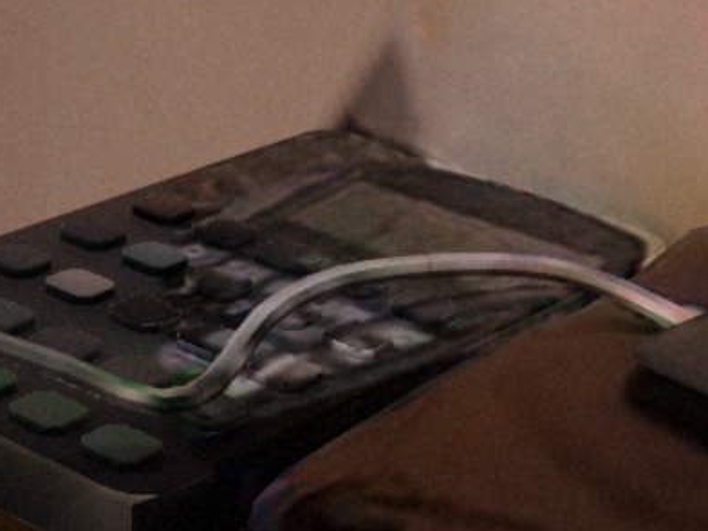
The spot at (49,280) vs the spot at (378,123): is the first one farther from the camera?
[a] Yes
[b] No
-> [b] No
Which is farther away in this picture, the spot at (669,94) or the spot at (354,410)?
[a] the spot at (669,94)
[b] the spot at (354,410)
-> [a] the spot at (669,94)
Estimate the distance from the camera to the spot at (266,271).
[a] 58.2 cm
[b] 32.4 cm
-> [a] 58.2 cm
